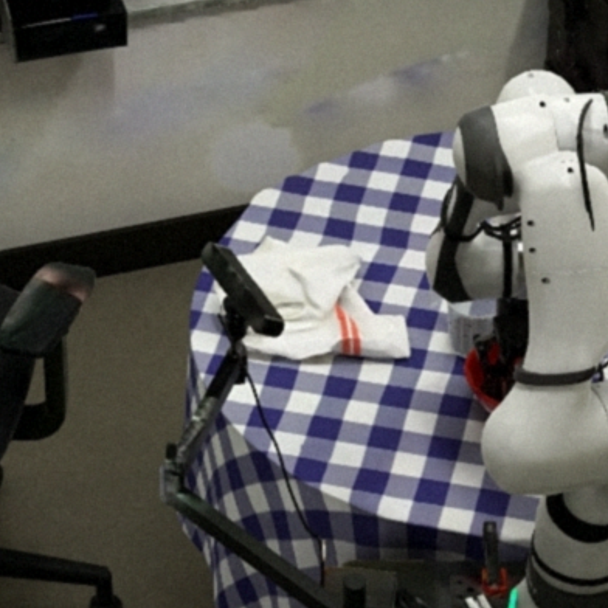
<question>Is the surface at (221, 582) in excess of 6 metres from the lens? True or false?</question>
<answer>false</answer>
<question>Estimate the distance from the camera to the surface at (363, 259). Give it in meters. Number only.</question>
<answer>3.66</answer>
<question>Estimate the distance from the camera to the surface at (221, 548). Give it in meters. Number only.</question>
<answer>3.52</answer>
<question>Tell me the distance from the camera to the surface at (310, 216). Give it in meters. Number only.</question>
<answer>3.74</answer>
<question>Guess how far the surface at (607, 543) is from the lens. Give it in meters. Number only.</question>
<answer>2.81</answer>
